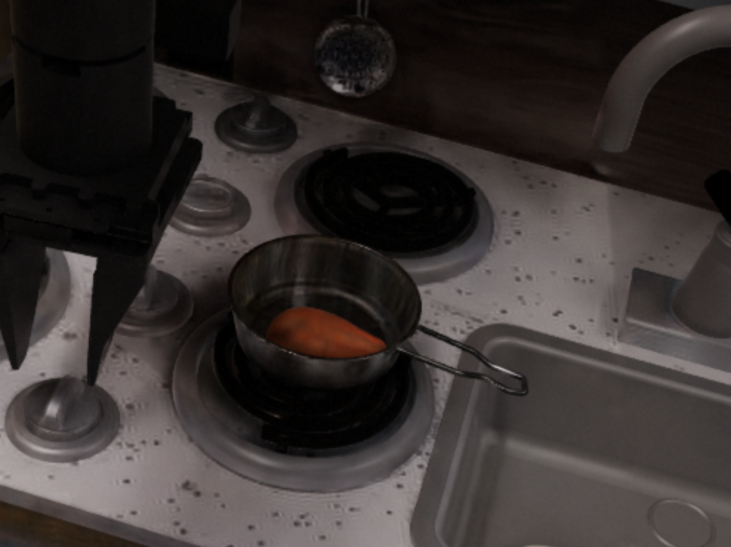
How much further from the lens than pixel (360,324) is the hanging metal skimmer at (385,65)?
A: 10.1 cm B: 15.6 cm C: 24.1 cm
B
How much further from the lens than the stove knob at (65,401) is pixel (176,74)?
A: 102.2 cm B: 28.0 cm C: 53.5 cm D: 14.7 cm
B
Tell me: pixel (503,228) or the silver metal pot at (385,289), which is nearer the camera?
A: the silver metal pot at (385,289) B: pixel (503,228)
A
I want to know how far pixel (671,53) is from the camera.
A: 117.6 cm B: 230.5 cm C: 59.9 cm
C
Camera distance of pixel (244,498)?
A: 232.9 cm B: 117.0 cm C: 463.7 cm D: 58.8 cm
D
